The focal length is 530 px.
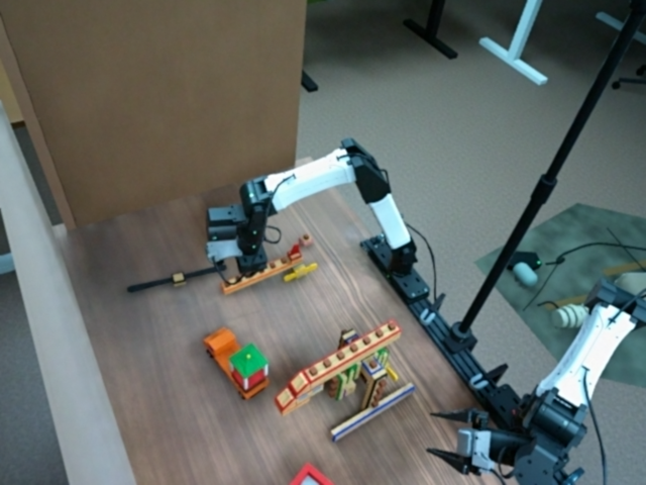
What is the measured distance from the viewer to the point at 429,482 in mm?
1097

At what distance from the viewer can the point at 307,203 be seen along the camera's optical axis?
163.0 cm

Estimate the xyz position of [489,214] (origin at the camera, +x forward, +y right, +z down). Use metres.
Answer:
(2.779, 0.879, -0.147)

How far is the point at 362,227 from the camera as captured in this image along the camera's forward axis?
5.188ft

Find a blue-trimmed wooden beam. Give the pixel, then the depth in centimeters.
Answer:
[387,404], 117.1 centimeters

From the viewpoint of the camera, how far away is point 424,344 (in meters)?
1.325

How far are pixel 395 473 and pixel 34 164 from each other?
2461 millimetres

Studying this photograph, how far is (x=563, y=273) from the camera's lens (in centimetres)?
254.4

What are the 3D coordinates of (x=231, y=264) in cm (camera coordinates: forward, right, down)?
(143.9, -25.0, 5.9)

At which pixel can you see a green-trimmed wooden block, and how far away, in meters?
(335, 393), 1.153 meters

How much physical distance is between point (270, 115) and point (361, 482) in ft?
3.321

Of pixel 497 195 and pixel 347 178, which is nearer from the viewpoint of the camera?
pixel 347 178

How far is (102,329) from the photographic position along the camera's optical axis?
1.266 meters

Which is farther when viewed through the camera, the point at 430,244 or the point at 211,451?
the point at 430,244

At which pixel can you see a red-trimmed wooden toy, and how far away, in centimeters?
(285,403), 102.1 centimeters

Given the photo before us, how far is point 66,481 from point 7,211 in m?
1.514

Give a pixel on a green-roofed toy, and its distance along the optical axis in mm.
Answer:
[250,366], 1107 mm

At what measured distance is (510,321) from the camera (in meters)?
2.319

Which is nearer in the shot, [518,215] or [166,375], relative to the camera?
[166,375]

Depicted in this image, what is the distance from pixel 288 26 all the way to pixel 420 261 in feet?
4.673

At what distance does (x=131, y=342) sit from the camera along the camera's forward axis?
125.1 cm

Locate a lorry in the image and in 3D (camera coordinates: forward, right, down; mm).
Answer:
(226, 344), at (1210, -222, 234)
